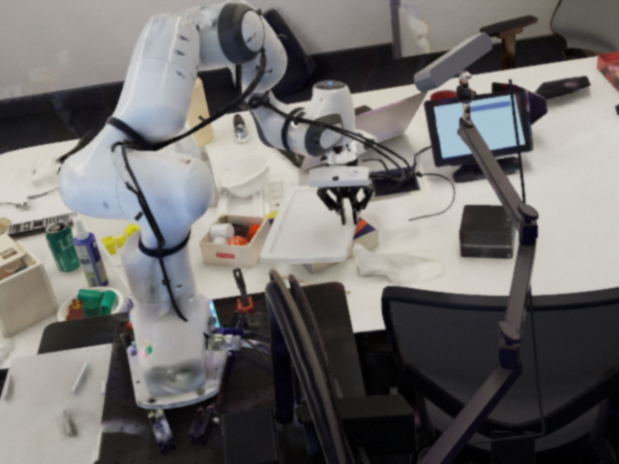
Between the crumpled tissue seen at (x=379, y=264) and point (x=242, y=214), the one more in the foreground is the crumpled tissue seen at (x=379, y=264).
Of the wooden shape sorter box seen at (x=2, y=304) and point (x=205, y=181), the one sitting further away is the wooden shape sorter box seen at (x=2, y=304).
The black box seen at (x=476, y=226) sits 1.94 m from the camera.
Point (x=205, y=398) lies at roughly 1.40 m from the camera.
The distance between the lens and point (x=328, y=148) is 1.80 m.
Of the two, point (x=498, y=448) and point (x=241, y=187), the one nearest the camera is point (x=498, y=448).
